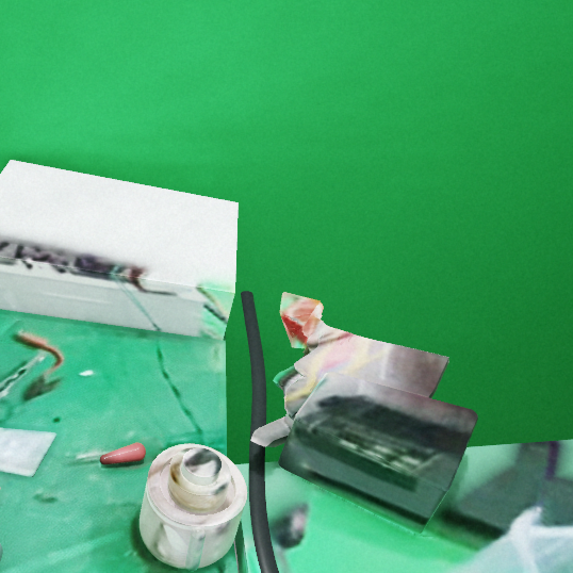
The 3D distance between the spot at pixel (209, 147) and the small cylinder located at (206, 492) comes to 0.423 meters.
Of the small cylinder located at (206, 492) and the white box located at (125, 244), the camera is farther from the white box.
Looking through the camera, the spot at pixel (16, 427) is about 0.550 meters away.
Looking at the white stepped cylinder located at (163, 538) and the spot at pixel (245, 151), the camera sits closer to the white stepped cylinder located at (163, 538).
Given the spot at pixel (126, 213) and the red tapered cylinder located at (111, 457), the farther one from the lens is the spot at pixel (126, 213).
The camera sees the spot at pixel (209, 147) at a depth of 0.776 meters.
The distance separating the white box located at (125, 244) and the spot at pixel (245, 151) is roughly 0.201 meters.
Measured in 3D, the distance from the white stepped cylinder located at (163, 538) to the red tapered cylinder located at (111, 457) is 0.088 meters.
